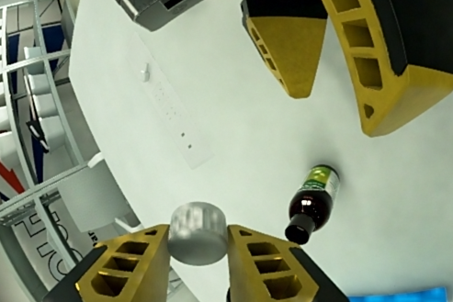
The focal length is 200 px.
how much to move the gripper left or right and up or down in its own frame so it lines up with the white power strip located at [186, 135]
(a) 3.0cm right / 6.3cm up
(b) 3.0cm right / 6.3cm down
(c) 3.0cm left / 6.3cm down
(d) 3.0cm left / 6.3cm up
c
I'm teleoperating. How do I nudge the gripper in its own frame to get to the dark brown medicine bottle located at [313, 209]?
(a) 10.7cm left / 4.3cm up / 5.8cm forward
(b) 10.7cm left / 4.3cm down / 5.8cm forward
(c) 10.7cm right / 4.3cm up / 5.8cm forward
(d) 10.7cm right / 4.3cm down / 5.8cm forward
d
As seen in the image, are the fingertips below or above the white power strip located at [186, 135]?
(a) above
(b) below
b
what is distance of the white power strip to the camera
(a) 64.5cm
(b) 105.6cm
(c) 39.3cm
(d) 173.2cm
c
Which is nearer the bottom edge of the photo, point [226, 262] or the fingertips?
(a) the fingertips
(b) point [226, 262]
b
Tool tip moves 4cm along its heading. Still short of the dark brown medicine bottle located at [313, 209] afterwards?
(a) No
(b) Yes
b
